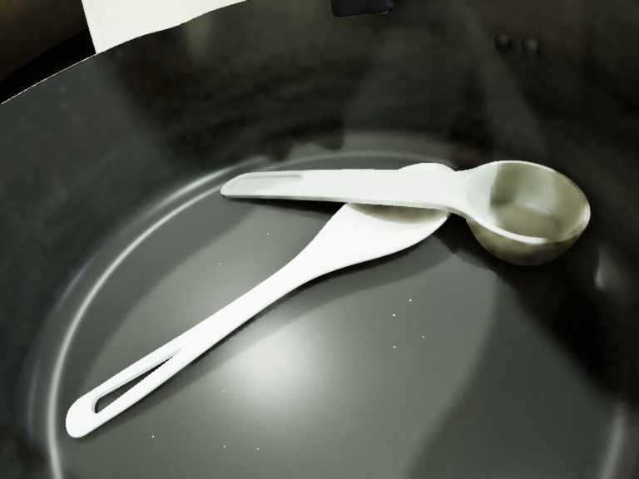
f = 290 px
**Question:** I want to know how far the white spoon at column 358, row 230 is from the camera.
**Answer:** 9.2 centimeters

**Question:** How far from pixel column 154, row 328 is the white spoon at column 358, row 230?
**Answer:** 7.2 centimeters

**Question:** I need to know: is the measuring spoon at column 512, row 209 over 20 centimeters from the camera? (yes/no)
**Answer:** no

